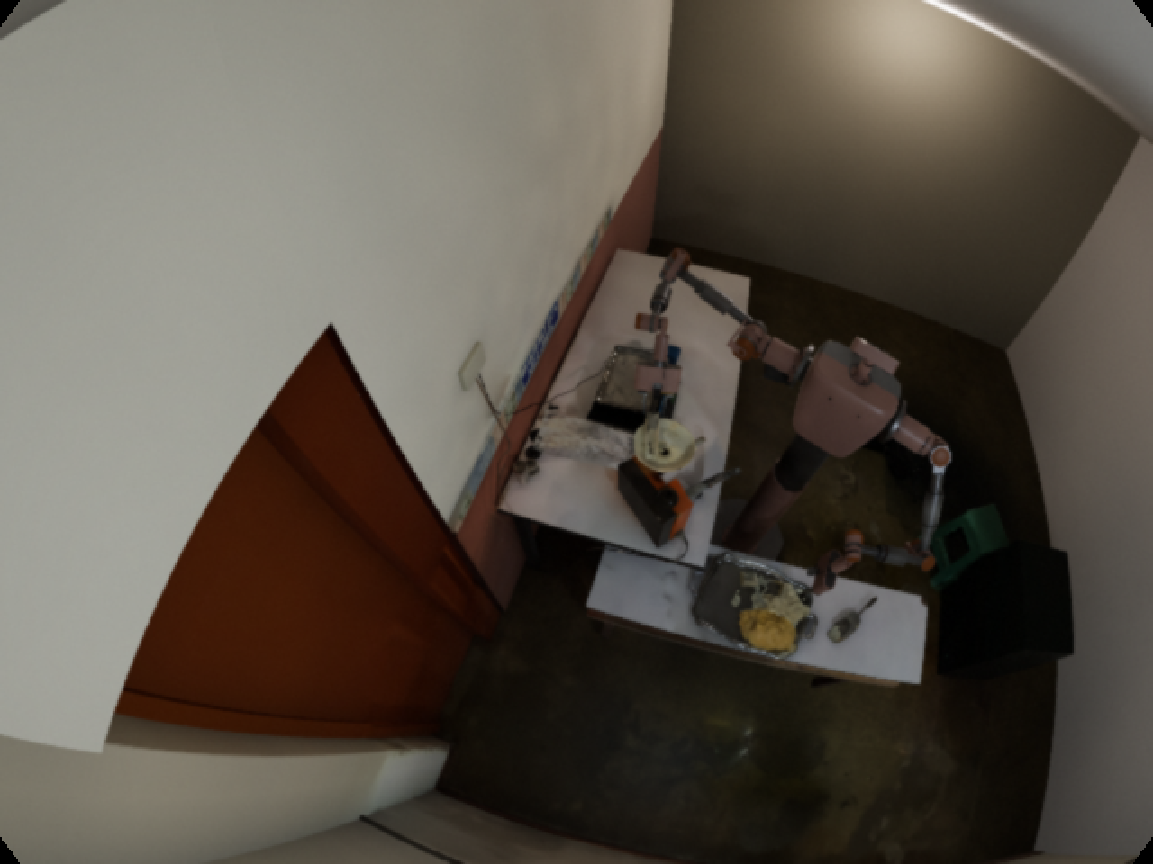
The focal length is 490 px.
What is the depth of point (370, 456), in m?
0.939
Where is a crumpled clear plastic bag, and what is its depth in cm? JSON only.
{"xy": [566, 443], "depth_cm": 188.3}
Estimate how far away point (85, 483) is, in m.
0.327
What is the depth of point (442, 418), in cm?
119.6
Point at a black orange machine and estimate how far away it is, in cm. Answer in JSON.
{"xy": [642, 483], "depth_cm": 157.6}
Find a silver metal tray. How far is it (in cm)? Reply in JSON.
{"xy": [716, 594], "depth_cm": 176.6}
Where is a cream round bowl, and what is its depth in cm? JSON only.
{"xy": [674, 441], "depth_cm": 159.9}
